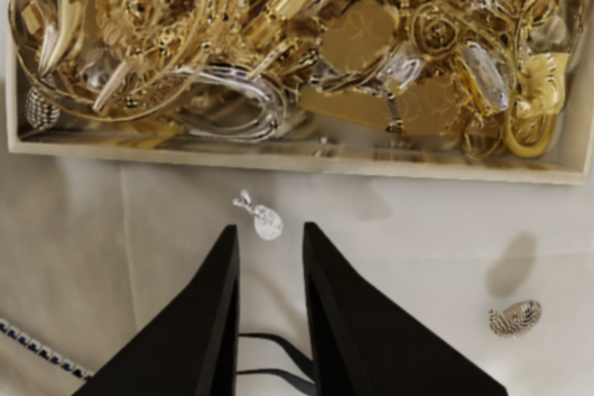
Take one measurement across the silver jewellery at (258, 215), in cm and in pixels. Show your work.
Real size ≈ 1.7 cm
Endpoints: (242, 198), (278, 235)
Size in the image = √((278 − 242)² + (235 − 198)²) = 52 px
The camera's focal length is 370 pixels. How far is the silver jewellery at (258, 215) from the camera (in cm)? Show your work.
Depth = focal length × real size / size in the image = 370 × 1.7 / 52 = 12.1 cm
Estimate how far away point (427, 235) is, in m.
0.128
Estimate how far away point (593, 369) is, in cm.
15.3
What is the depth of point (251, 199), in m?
0.126
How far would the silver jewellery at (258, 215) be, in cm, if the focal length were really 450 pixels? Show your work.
Depth = focal length × real size / size in the image = 450 × 1.7 / 52 = 14.7 cm
